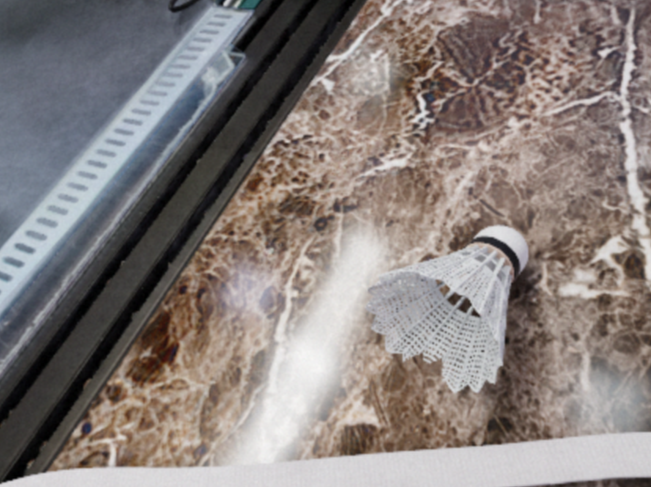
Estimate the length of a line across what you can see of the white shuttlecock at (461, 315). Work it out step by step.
Real size ≈ 5.6 cm
Edge pixels: (436, 257), (491, 383)
Apparent size = √((491 − 436)² + (383 − 257)²) = 137 px
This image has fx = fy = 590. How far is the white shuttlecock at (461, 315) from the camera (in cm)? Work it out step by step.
Depth = focal length × real size / apparent size = 590 × 5.6 / 137 = 24.1 cm
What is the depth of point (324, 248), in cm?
32.4
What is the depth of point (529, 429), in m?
0.243
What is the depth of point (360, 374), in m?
0.275
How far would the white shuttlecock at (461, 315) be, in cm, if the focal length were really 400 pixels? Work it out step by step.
Depth = focal length × real size / apparent size = 400 × 5.6 / 137 = 16.4 cm
